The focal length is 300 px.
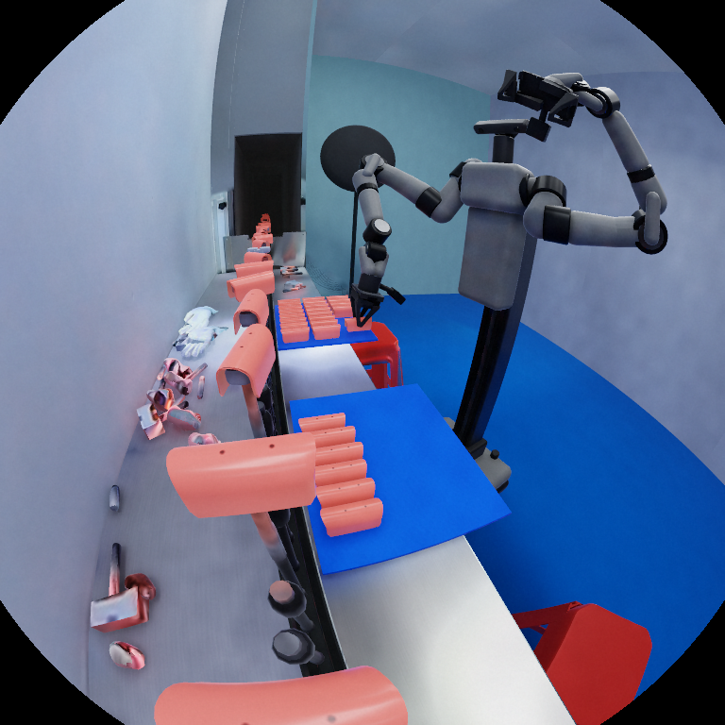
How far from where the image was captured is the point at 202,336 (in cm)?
70.3

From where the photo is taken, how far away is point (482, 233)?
0.730m

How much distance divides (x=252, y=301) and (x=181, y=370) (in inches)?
15.42

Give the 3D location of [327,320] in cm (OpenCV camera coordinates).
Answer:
(-9.9, -11.7, 82.3)

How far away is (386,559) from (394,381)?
1.244 meters

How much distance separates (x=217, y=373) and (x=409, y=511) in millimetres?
301

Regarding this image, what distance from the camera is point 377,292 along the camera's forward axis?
2.521 feet

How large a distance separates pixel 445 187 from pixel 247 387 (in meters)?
0.844

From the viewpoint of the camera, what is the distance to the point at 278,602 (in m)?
0.144

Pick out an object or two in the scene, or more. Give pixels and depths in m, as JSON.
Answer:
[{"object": "orange shell", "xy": [251, 300], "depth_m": 0.318}, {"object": "black conveyor", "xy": [296, 646], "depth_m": 0.109}]

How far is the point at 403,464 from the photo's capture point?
1.424 ft

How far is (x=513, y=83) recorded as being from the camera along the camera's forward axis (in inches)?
12.02

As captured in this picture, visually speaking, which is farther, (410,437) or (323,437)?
(410,437)

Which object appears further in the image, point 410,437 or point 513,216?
point 513,216

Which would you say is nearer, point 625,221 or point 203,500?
point 203,500

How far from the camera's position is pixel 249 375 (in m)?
0.203

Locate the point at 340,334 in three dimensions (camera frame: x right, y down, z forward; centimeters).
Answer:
(-6.1, -7.7, 82.1)

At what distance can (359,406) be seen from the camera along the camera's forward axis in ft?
1.819
